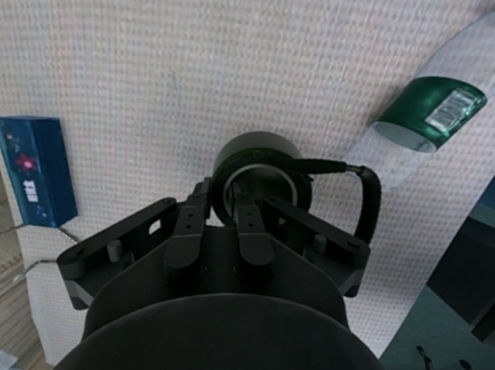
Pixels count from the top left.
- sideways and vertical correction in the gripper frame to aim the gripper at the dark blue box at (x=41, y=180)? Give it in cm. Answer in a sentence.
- The gripper should go 25.8 centimeters to the left and 2.7 centimeters down.
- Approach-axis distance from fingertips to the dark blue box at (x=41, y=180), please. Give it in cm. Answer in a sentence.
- That'd be 9.8 centimeters.
